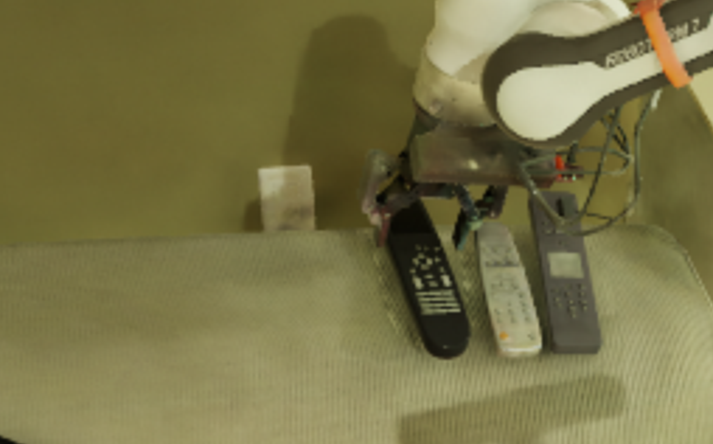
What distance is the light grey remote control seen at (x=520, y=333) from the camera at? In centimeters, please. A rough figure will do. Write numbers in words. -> One hundred thirty-five centimetres.
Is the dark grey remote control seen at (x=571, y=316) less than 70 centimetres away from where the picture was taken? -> No.
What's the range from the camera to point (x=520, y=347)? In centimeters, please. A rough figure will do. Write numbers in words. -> One hundred thirty-four centimetres.
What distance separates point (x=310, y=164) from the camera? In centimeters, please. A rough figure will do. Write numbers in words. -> One hundred ninety-six centimetres.
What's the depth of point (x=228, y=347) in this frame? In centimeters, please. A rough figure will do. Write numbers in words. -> One hundred thirty-four centimetres.
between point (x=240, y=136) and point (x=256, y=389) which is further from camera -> Point (x=240, y=136).
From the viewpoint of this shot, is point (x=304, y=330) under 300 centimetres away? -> Yes.
